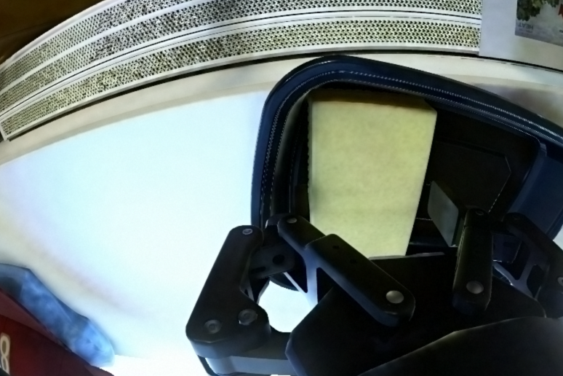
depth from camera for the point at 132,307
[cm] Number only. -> 29.2
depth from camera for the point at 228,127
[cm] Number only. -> 16.4
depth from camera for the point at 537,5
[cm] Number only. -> 22.3
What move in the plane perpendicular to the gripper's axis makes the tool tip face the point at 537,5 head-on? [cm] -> 25.0 to the right, then 18.7 up
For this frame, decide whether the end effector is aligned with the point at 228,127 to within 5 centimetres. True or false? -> False.
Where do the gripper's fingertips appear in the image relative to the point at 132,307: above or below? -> Above.
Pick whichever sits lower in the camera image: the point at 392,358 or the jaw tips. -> The point at 392,358.
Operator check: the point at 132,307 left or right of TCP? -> left
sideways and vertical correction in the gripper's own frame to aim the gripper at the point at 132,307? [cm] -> 24.0 to the left, then 16.5 down
